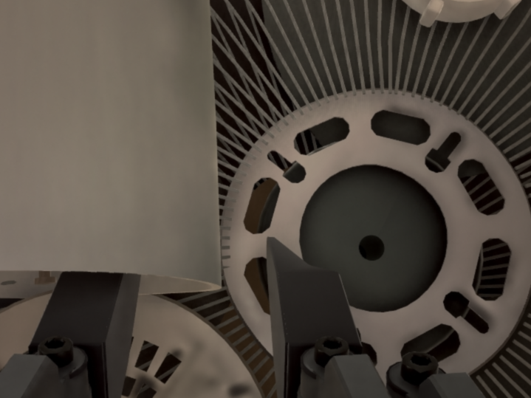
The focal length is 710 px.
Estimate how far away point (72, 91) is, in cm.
13.2
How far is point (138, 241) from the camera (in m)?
0.14
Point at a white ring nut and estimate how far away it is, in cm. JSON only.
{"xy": [468, 6], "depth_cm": 21.2}
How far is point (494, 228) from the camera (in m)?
0.21
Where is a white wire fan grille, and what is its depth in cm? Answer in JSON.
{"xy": [387, 346], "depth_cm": 20.7}
